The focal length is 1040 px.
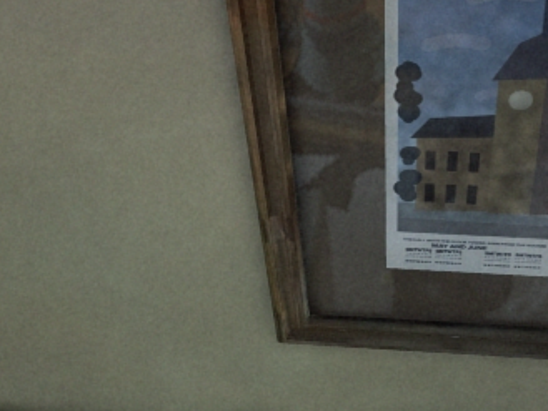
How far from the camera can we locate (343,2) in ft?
2.47

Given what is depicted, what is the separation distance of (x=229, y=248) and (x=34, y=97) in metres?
0.22

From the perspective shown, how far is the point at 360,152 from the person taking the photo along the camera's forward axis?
85.1 centimetres

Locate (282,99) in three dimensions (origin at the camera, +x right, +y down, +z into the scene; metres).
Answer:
(0.007, -0.083, 0.817)

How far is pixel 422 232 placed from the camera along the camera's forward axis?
35.55 inches

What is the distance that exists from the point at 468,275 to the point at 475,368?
145 mm

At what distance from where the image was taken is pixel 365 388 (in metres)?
1.09

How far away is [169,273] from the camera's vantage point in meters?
1.01

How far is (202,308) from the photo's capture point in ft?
3.40

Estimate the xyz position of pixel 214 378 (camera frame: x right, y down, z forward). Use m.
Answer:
(-0.064, 0.185, 1.119)

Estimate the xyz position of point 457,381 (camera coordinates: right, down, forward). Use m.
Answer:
(0.187, 0.180, 1.055)

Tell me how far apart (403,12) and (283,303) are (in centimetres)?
34.2

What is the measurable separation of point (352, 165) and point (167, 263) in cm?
23.1

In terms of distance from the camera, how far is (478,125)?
0.81 metres

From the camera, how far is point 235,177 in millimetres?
901

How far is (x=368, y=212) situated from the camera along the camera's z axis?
89.8 centimetres
